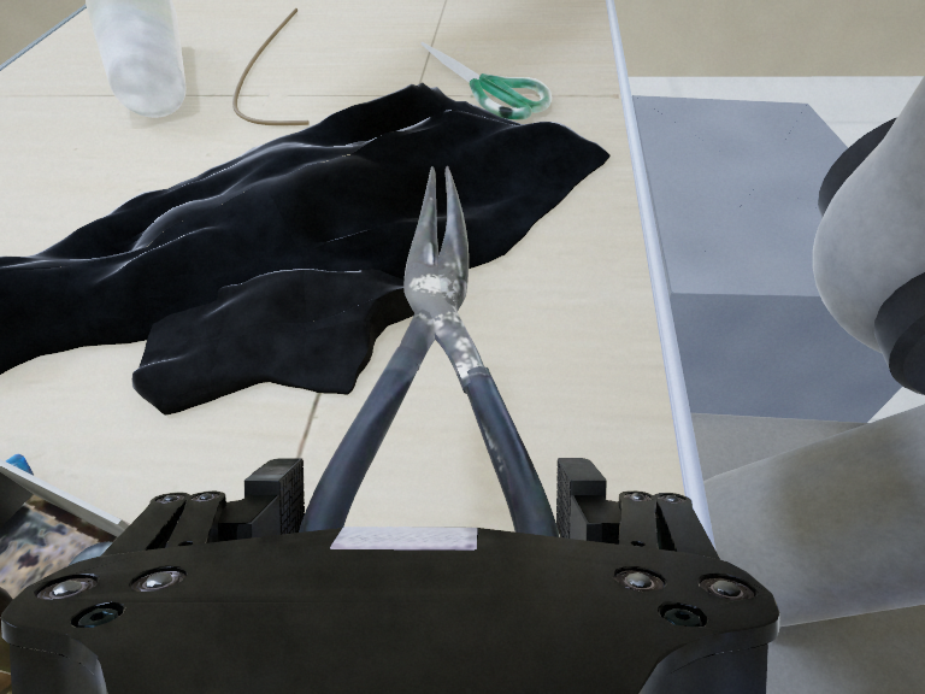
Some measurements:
**State the up/down offset of the green scissors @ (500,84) from the gripper's pointing line in the gripper's frame.**
Up: 227 millimetres

**Horizontally speaking, is the green scissors right of the tool tip?**
Yes

**Question for the scene: gripper goes 100 millimetres ahead in its facing direction — is the green scissors still beyond it?**
Yes

